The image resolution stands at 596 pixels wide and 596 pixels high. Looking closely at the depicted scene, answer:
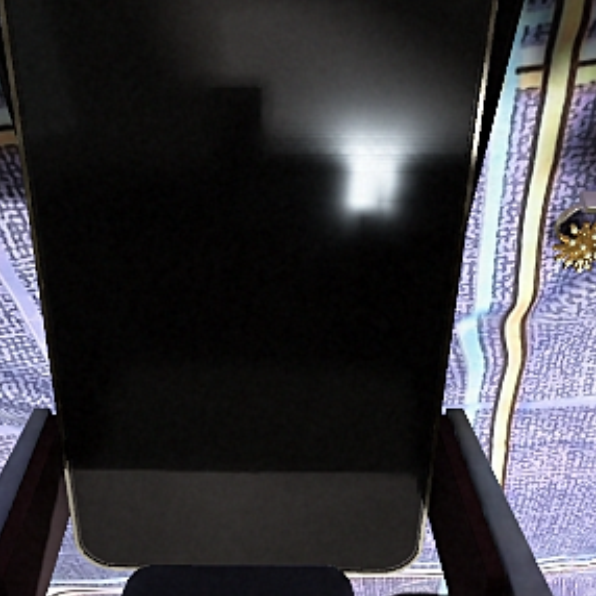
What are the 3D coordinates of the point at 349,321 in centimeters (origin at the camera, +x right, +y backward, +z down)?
(0.9, -13.8, 0.4)

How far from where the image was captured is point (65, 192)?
124mm

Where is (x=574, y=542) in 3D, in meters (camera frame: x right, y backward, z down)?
(0.140, -0.392, 0.124)

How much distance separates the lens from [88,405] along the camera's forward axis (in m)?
0.146

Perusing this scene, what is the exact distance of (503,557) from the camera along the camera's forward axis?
0.125 meters

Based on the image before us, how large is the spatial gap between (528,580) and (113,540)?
0.288 ft

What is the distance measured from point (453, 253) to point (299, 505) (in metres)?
0.064

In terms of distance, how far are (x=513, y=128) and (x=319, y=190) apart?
104 millimetres

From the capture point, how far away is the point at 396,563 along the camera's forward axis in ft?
0.551

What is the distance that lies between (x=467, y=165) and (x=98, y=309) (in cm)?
7.0

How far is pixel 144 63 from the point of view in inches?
4.51

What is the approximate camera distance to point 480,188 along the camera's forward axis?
22.1 centimetres

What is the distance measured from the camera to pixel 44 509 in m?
0.140

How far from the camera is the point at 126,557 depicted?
165mm
